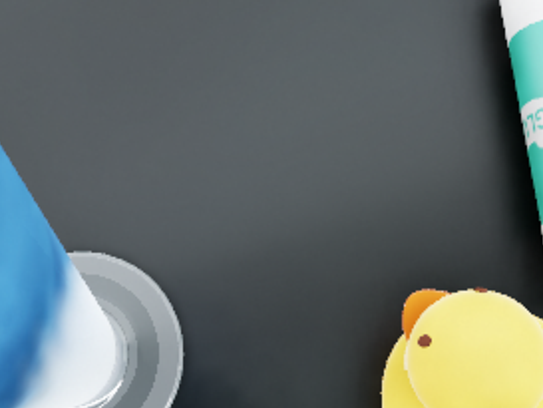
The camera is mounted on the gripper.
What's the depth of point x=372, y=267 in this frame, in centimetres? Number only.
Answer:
18.2
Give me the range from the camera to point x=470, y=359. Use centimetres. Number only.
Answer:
13.3
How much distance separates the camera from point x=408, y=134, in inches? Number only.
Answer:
7.5
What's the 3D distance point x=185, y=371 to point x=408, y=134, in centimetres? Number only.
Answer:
8.1
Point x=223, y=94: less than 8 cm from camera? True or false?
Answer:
False
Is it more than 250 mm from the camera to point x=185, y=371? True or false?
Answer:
False
